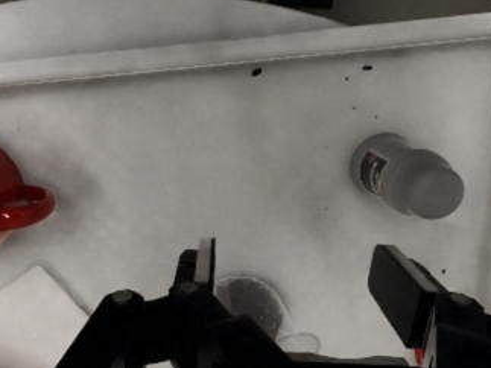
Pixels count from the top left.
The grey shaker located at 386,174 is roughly 0.036 metres across.
